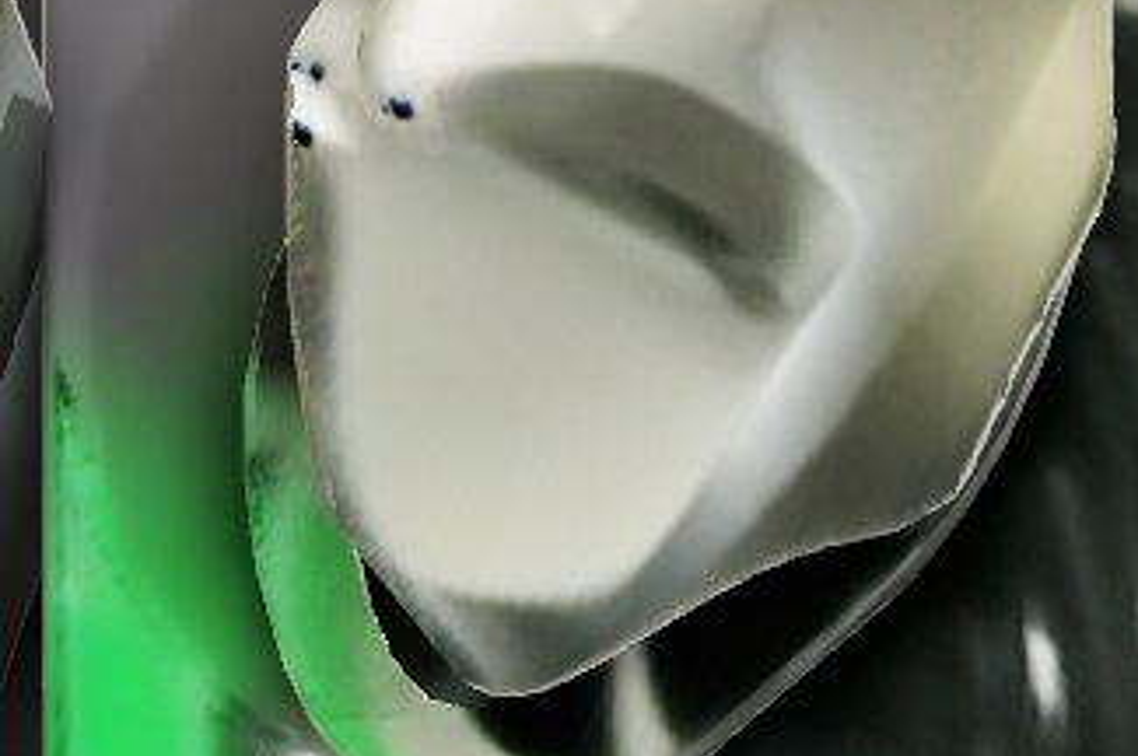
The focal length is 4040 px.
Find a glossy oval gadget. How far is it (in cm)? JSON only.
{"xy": [628, 327], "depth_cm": 38.7}
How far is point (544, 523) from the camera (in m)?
0.378
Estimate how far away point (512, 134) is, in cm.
39.5
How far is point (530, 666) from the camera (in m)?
0.373
